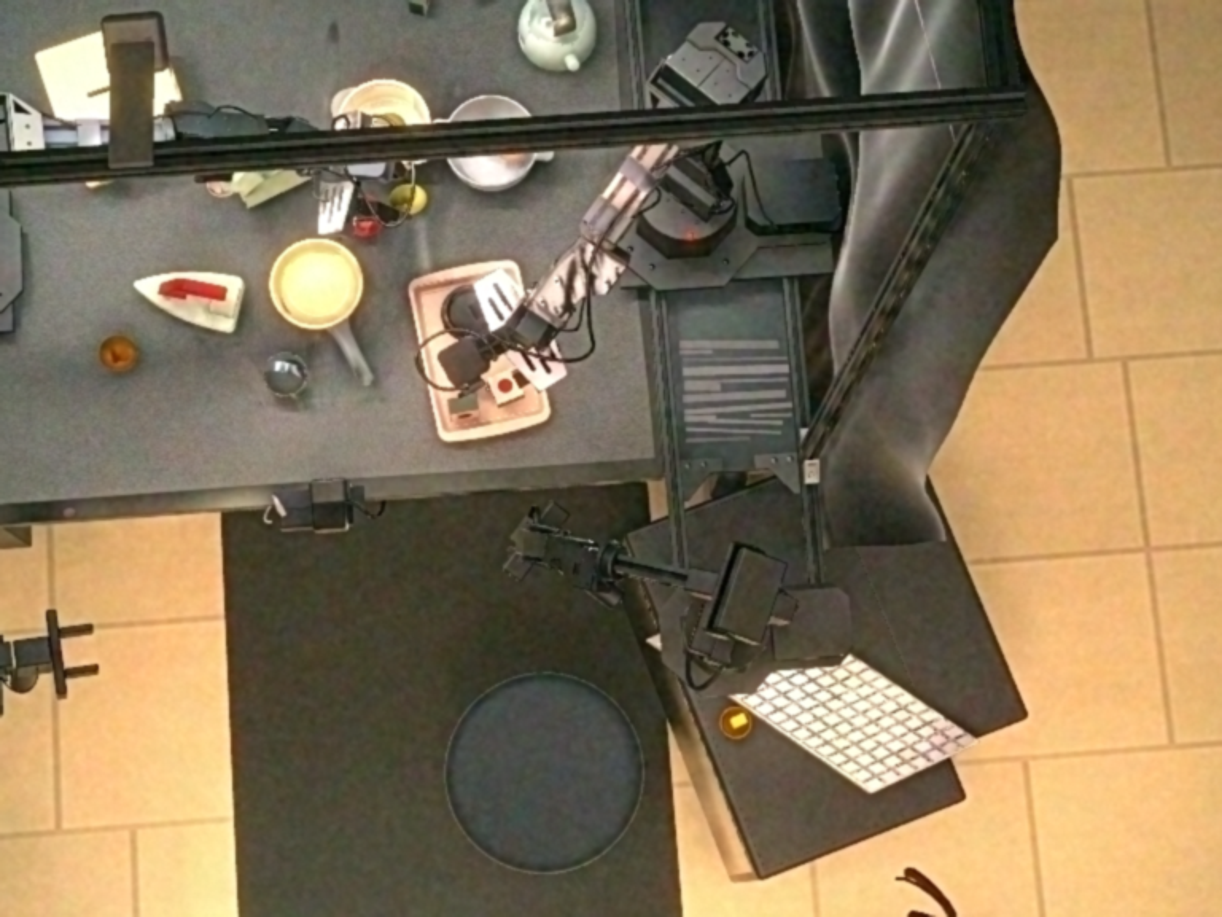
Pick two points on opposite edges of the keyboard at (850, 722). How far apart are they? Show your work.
Actual size ≈ 13.9 cm
Opposite edges: (824, 762), (883, 676)
Size in the image = √((883 − 824)² + (762 − 676)²) = 104 px
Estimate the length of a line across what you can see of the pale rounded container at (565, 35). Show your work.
Actual size ≈ 9.9 cm
Opposite edges: (518, 35), (596, 35)
Size in the image = 596 − 518 = 78 px
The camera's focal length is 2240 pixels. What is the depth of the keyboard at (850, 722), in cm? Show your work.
Depth = focal length × actual size ÷ size in the image = 2240 × 13.9 ÷ 104 = 299.4 cm
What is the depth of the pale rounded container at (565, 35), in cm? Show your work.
Depth = focal length × actual size ÷ size in the image = 2240 × 9.9 ÷ 78 = 284.3 cm
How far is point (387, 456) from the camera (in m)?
2.793
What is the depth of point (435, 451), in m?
2.795
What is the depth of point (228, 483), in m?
2.782
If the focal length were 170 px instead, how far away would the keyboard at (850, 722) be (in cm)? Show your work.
Depth = focal length × actual size ÷ size in the image = 170 × 13.9 ÷ 104 = 22.7 cm
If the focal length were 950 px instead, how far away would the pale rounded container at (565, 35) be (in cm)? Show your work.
Depth = focal length × actual size ÷ size in the image = 950 × 9.9 ÷ 78 = 120.6 cm
